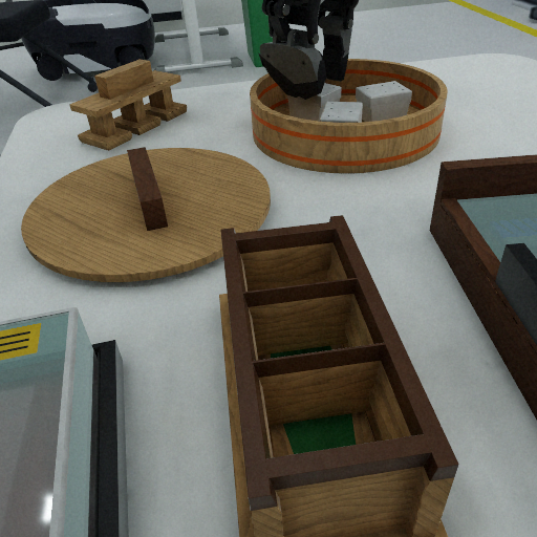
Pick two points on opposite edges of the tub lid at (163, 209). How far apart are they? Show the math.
Real size: about 17.1 cm
Endpoints: (23, 238), (269, 188)
Size in the image = sqrt((269 - 23)^2 + (238 - 188)^2) = 251 px
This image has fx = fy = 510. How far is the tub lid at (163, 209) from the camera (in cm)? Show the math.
Depth = focal length * real size / size in the image = 510 * 17.1 / 251 = 34.7 cm
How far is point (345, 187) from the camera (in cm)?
39.2
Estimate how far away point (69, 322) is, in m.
0.217
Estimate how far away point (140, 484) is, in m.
0.208
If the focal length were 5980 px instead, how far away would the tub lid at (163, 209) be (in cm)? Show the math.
Depth = focal length * real size / size in the image = 5980 * 17.1 / 251 = 407.4 cm
